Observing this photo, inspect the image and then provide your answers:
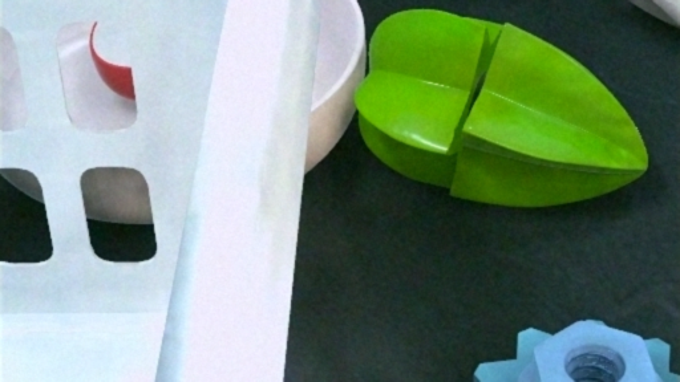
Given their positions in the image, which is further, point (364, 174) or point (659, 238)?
point (364, 174)

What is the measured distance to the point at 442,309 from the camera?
371mm

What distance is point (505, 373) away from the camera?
1.078 feet

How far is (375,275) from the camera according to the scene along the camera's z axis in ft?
1.254

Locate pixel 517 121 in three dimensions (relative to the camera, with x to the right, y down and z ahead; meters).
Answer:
(0.046, -0.018, 0.380)

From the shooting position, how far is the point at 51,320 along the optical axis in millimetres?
363

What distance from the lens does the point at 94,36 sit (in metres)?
0.434

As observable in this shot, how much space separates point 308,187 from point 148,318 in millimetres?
71

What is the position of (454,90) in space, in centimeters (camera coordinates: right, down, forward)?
(3.0, -2.6, 38.5)

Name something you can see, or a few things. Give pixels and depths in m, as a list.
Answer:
- green toy star fruit (534,118): 0.382 m

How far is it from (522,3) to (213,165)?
0.262 m

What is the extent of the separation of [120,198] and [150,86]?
59 millimetres

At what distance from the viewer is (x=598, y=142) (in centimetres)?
38.3

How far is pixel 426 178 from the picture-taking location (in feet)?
1.336

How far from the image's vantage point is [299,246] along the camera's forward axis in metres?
0.392

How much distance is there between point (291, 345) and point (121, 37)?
4.72 inches

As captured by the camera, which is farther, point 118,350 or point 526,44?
point 526,44

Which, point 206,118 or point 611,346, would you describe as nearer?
point 206,118
